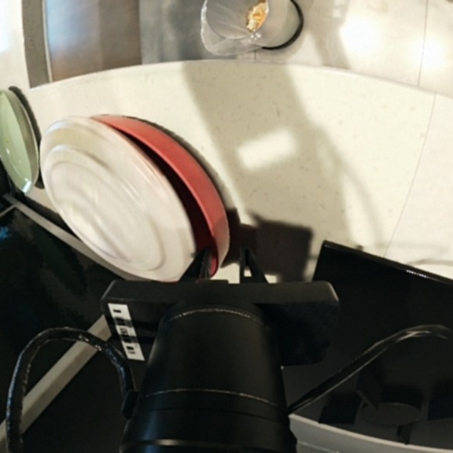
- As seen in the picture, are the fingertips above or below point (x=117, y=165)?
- below
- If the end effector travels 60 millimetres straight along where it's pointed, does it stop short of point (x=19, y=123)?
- yes
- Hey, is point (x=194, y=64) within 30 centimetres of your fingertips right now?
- yes
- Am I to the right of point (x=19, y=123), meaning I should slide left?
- yes
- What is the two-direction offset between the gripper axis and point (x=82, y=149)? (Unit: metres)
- 0.12 metres left, 0.08 metres up
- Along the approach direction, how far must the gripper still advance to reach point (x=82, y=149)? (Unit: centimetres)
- 2 centimetres
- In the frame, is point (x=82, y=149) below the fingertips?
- no
